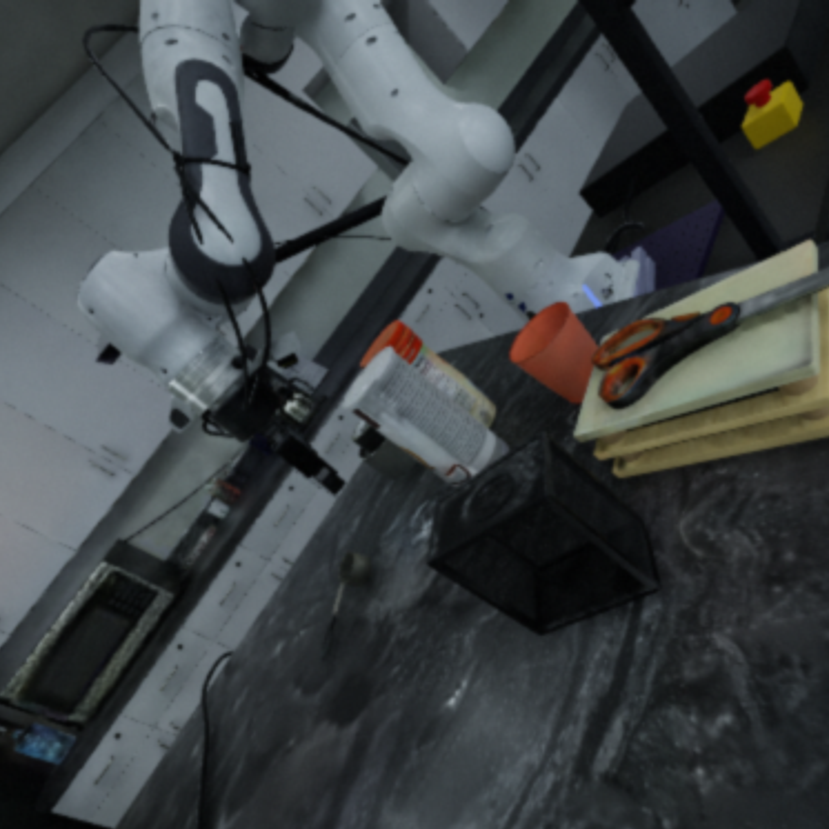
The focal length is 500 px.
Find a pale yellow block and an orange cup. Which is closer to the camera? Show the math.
Pale yellow block: pixel (765, 343), depth ≈ 28.5 cm
Orange cup: pixel (567, 352), depth ≈ 45.8 cm
Compare the depths: 28.5 < 45.8
Closer: pale yellow block
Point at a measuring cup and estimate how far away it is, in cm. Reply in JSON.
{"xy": [356, 574], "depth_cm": 61.8}
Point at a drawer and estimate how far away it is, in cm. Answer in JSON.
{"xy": [281, 510], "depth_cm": 227.8}
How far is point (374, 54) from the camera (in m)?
0.645
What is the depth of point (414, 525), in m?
0.629
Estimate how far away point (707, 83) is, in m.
1.026
